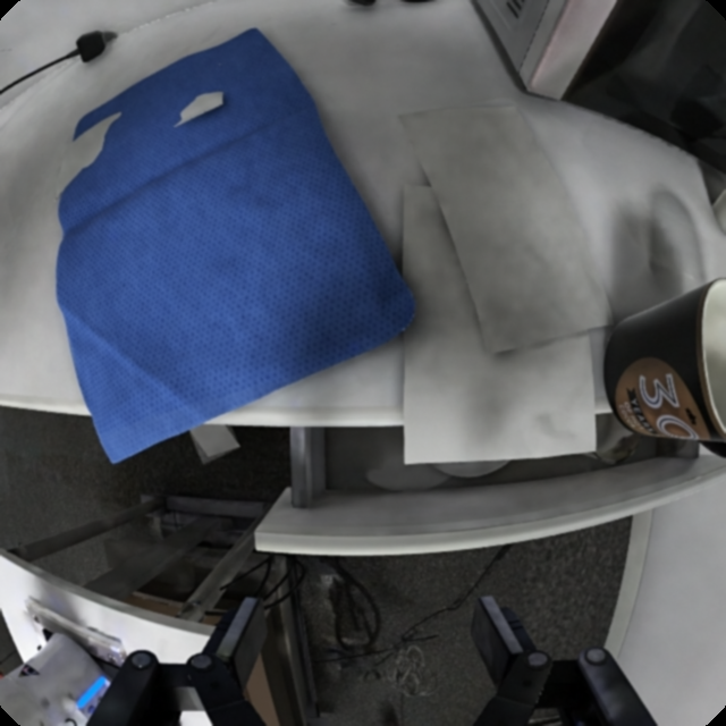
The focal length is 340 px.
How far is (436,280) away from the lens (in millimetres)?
202

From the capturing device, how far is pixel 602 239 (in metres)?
0.209

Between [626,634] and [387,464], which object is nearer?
[387,464]

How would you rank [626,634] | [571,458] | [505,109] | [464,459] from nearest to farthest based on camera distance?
[464,459]
[505,109]
[571,458]
[626,634]

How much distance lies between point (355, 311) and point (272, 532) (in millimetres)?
184

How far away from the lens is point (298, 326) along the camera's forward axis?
19.2cm

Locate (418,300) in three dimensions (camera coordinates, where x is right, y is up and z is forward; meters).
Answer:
(0.033, 0.037, 0.200)

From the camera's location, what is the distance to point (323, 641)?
0.966 m

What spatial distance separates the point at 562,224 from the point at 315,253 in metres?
0.175

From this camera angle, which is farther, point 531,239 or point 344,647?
point 344,647

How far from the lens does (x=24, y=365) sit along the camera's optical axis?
0.654ft

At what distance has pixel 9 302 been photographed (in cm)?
20.8

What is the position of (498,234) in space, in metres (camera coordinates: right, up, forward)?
(0.089, 0.085, 0.204)

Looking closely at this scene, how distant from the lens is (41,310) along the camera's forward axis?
0.675ft

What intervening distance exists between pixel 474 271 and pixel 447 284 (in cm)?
1.9

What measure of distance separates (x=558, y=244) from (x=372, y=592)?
1.180 m

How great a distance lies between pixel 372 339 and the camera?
193mm
